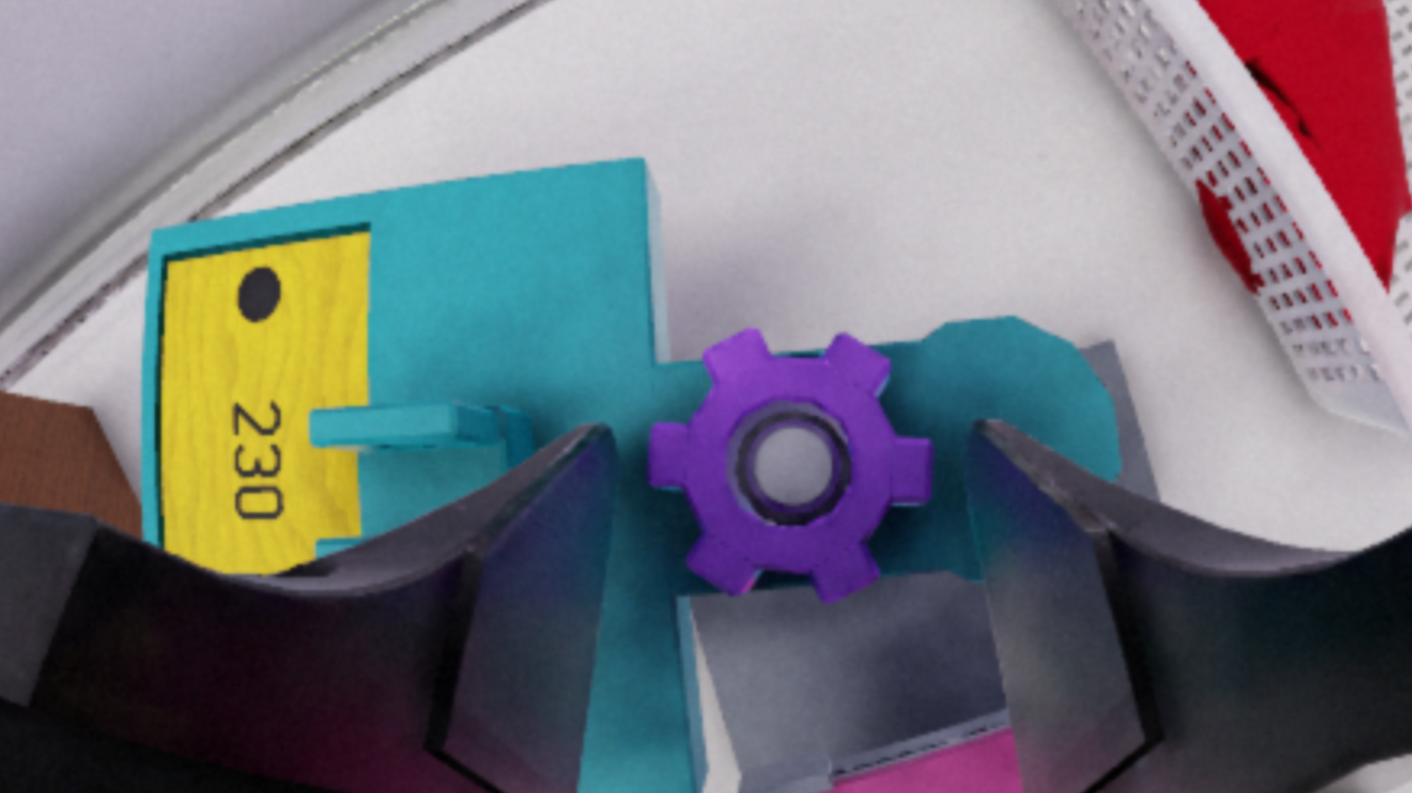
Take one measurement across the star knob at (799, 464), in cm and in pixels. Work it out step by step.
Physical size ≈ 4.7 cm
Edge pixels: (648, 454), (931, 474)
Size in pixels = √((931 − 648)² + (474 − 454)²) = 284 px
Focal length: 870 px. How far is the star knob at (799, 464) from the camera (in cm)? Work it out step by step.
Depth = focal length × physical size ÷ size in pixels = 870 × 4.7 ÷ 284 = 14.4 cm
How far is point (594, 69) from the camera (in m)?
0.330
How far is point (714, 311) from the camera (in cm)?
31.2
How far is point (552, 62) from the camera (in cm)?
33.1
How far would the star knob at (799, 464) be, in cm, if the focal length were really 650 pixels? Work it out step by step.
Depth = focal length × physical size ÷ size in pixels = 650 × 4.7 ÷ 284 = 10.8 cm
